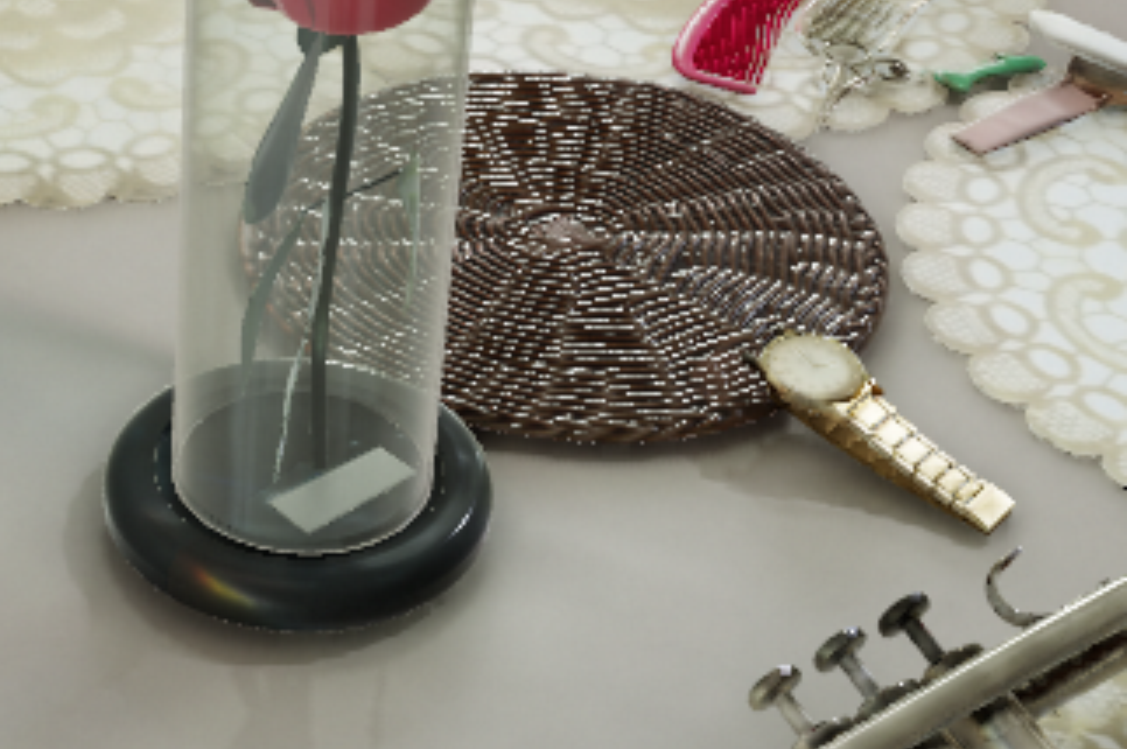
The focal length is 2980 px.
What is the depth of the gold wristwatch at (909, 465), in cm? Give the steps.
Actual size ≈ 10.0 cm
Opposite edges: (774, 339), (983, 535)
Size in pixels = √((983 − 774)² + (535 − 339)²) = 287 px
Depth = focal length × actual size ÷ size in pixels = 2980 × 10.0 ÷ 287 = 103.8 cm
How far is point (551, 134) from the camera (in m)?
1.215
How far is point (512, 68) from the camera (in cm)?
127.0
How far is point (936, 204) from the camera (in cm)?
119.3
